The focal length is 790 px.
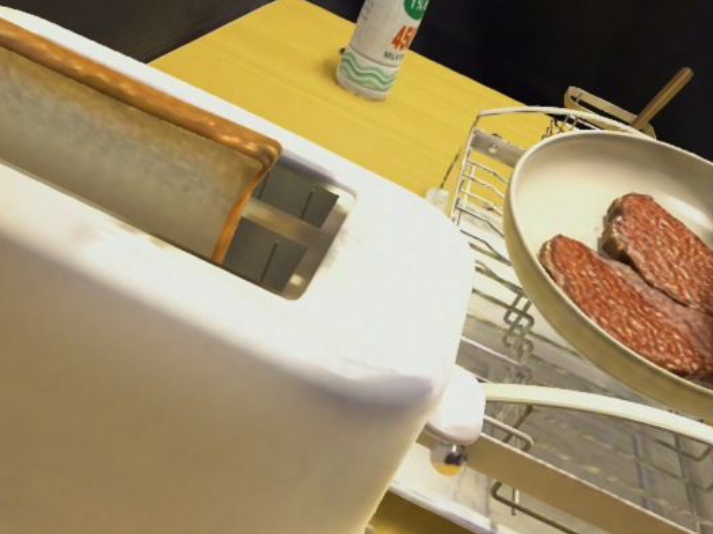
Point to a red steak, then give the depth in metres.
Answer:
(698, 271), 0.462 metres

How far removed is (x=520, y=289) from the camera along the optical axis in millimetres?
473

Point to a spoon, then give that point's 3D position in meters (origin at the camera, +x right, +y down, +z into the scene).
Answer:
(685,72), at (0.360, -0.213, 0.870)

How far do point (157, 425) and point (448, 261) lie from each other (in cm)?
11.4

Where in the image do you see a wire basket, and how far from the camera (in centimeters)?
(597, 104), 88.5 centimeters

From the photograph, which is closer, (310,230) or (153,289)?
(153,289)

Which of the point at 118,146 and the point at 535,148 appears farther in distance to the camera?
the point at 535,148

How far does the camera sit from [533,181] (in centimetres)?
49.0

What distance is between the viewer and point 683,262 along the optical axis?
46.4 cm

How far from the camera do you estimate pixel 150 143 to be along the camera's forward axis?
9.36 inches

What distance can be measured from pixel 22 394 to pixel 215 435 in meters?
0.060

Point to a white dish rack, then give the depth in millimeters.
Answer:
(525, 472), 349 millimeters

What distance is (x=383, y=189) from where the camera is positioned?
30.7 cm

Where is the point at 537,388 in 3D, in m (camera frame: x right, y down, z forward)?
(0.074, 0.050, 0.326)

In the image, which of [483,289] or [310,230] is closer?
[310,230]

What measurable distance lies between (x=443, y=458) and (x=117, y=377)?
155 mm

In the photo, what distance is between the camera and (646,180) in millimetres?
528

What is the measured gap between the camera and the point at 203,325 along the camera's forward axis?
0.212 meters

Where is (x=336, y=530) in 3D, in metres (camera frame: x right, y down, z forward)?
(-0.006, 0.082, 0.247)

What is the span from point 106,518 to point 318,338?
97 millimetres

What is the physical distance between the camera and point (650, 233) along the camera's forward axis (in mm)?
474
